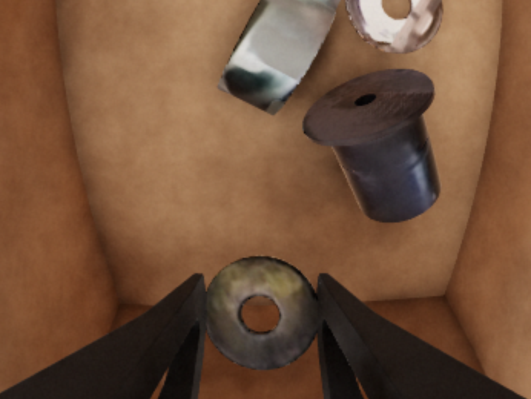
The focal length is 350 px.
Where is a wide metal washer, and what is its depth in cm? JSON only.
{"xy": [252, 352], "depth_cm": 10.9}
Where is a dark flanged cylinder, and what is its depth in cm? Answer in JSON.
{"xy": [346, 117], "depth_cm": 10.6}
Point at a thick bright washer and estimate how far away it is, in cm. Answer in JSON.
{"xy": [395, 40], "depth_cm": 11.5}
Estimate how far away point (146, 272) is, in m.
0.175
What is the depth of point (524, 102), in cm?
10.6
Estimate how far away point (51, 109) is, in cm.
11.6
